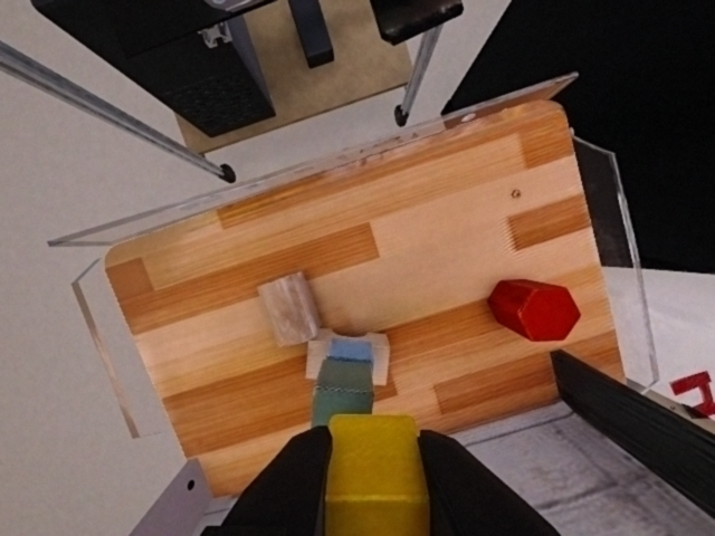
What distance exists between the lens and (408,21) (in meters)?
0.18

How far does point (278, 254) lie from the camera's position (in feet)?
0.66

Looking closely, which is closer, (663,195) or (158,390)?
(158,390)

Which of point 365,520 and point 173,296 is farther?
point 173,296

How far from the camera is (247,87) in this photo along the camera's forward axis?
1.414 feet

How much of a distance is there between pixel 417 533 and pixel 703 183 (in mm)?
443

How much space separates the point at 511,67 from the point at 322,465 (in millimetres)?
616

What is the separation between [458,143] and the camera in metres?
0.19

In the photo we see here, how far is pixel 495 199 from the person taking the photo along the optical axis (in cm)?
19.5

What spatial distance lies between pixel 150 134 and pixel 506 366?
2.031ft

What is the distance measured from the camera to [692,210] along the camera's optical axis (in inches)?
10.90

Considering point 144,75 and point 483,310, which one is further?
point 144,75

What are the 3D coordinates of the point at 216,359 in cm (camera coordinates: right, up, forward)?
(-12.3, -7.9, 20.8)

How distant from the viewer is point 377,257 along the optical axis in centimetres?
20.0

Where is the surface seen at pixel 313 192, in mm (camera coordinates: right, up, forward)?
(-36, 61, 195)

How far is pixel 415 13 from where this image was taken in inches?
7.09

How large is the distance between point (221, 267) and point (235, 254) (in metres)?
0.02

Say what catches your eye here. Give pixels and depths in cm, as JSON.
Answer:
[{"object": "red hexagonal block", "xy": [554, 321], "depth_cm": 16.2}, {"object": "blue block", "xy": [358, 348], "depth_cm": 16.1}, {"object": "plain wooden block", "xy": [302, 325], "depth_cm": 17.3}]
